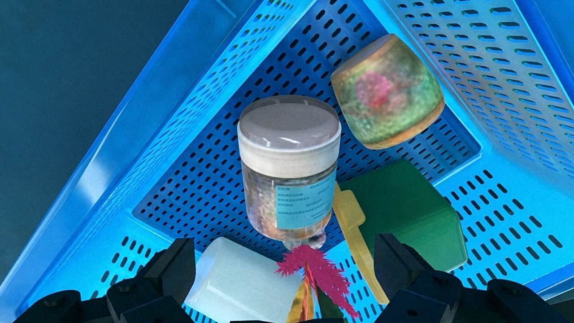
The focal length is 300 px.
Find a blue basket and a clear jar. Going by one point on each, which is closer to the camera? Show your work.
Blue basket: pixel (151, 141), depth: about 12.8 cm
Clear jar: pixel (311, 211), depth: about 19.6 cm
Depths: 12.8 < 19.6
Answer: blue basket
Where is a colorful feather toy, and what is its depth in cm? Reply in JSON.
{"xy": [311, 261], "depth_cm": 25.4}
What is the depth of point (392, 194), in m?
0.22
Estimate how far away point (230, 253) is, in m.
0.27
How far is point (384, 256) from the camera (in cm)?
12.7
